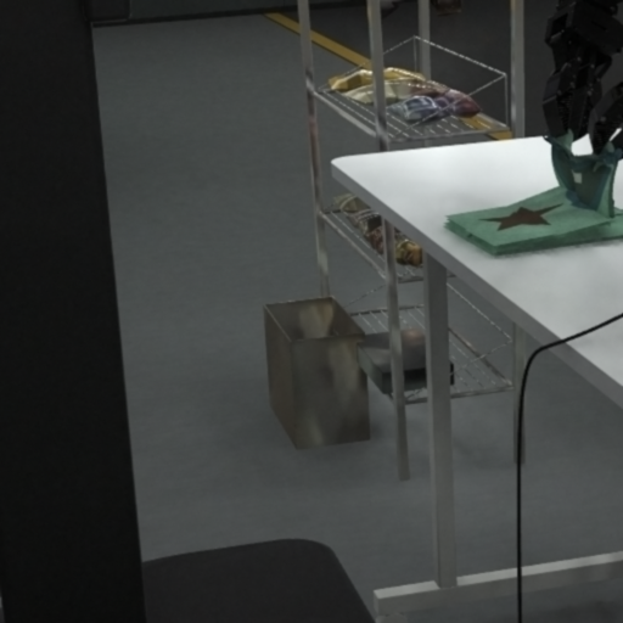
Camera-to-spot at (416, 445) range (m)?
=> around 3.36 metres
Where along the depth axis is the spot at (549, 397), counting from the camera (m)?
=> around 3.59 metres
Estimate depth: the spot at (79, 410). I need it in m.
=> around 1.84 metres
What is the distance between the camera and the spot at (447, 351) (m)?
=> around 2.47 metres
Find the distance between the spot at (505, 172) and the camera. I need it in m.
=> around 2.31 metres
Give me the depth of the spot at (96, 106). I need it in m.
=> around 1.76 metres
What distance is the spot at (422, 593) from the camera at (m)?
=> around 2.57 metres
